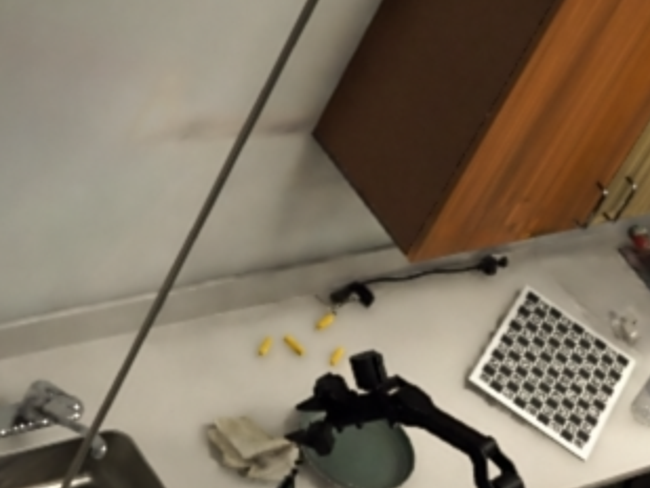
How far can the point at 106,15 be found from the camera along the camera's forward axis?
4207 mm

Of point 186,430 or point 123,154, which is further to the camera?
point 186,430

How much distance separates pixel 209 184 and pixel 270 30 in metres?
0.401

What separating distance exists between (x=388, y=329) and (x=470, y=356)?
19.1 centimetres

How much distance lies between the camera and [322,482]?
4914 millimetres

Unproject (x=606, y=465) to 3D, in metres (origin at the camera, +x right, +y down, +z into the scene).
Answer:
(0.592, 0.466, 5.283)

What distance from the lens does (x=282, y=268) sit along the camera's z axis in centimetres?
516.6

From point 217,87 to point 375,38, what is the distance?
326mm

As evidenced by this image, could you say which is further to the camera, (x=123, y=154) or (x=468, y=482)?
(x=468, y=482)

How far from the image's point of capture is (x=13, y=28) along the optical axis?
13.434ft

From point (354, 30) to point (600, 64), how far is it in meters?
0.471

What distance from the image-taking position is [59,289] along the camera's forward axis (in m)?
4.765

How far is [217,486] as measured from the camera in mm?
4794

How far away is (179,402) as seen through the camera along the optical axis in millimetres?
4916

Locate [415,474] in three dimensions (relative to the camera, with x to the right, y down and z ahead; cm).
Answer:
(18.1, 46.0, 503.4)

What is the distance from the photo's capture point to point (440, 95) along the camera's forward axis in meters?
4.557

